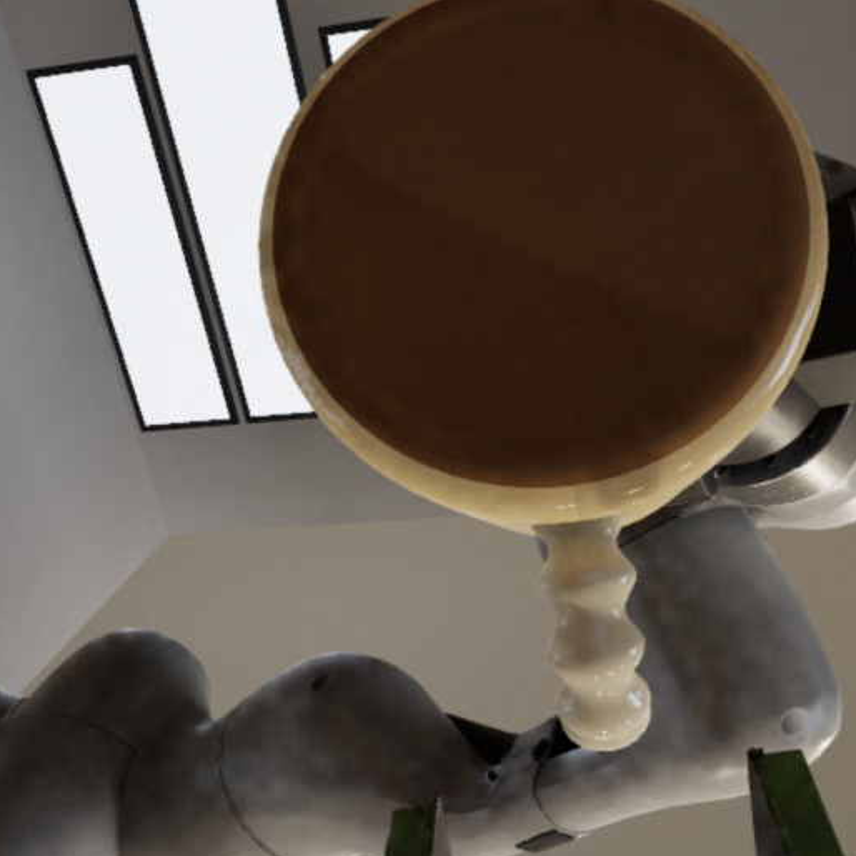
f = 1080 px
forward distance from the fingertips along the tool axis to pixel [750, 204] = 3.0 cm
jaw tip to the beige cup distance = 7.5 cm
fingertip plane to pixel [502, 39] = 4.5 cm
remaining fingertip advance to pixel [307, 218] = 3.4 cm
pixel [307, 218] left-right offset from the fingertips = left 4.5 cm
